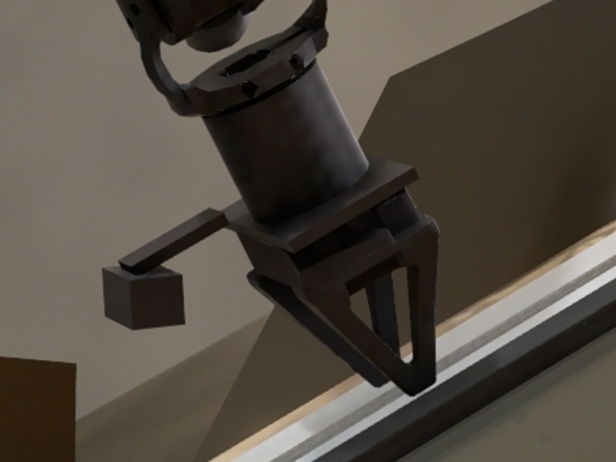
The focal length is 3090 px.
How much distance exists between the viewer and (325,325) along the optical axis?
4.612 ft

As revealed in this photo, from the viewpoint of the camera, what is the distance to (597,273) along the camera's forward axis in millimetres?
1454

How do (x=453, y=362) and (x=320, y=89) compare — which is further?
(x=453, y=362)

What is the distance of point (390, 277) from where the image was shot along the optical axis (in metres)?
1.414

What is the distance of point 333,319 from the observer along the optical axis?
135.0cm

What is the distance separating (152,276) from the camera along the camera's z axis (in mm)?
1339

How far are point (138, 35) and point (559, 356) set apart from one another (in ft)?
0.765

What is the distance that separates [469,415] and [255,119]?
0.160m

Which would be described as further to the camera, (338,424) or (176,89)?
(338,424)

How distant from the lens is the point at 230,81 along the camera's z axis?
1340 mm

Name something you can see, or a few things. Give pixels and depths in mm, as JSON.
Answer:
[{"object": "white strip", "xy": [283, 445], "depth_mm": 1418}]

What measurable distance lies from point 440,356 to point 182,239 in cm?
15.4

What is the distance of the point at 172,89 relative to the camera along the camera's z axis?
133.2 cm

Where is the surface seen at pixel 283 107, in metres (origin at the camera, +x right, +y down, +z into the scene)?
(-0.010, -0.053, 1.337)

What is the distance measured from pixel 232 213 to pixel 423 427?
5.40 inches

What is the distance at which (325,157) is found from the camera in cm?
134.7

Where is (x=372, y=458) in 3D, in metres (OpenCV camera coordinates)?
(0.028, 0.099, 1.342)

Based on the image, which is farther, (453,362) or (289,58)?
(453,362)
